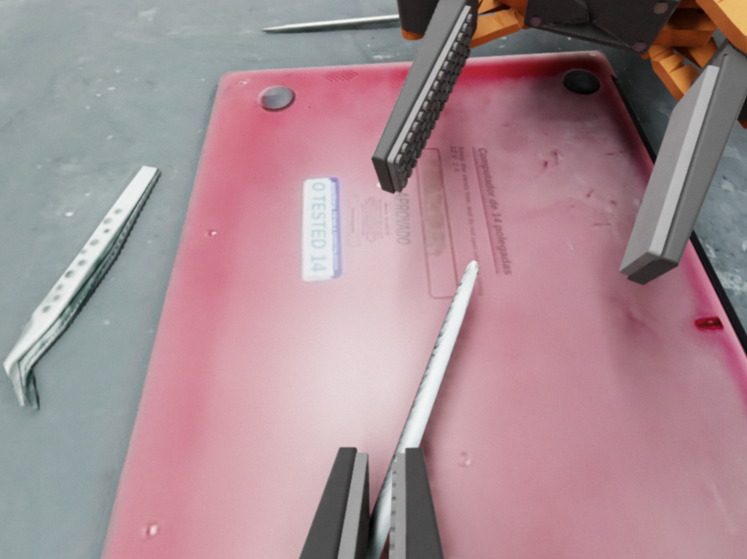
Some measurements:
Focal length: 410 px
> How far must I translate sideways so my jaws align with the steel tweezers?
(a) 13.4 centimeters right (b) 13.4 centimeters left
(b) 13.4 centimeters left
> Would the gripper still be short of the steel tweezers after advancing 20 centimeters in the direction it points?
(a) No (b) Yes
(a) No
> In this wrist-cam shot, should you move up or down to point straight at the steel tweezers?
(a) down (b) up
(b) up
